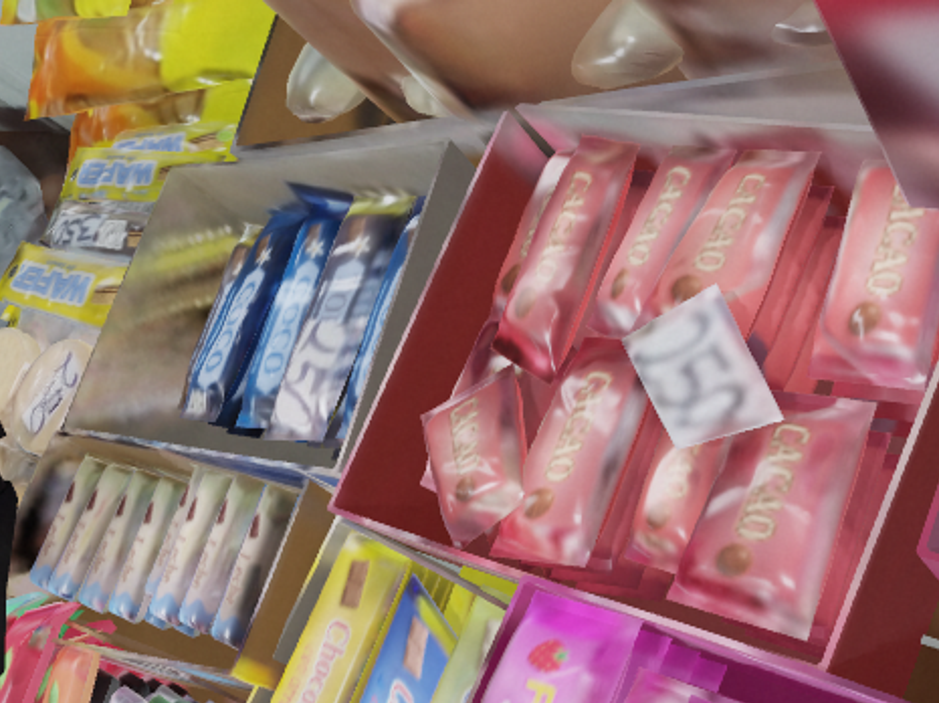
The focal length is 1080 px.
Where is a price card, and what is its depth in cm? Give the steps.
Position in the image: (693, 354)
Endpoints: (652, 399), (748, 351)
Size in pixels = sqrt((748 - 652)**2 + (399 - 351)**2) = 107 px
Actual size ~ 2.9 cm
Distance from the camera = focal length * actual size / size in pixels = 1080 * 2.9 / 107 = 29.3 cm
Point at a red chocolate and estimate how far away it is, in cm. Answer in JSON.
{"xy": [887, 295], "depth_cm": 29.3}
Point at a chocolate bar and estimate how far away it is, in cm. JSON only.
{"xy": [336, 675], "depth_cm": 37.6}
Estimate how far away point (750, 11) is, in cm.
34.2
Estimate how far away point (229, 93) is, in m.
0.561
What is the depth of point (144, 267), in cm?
49.8
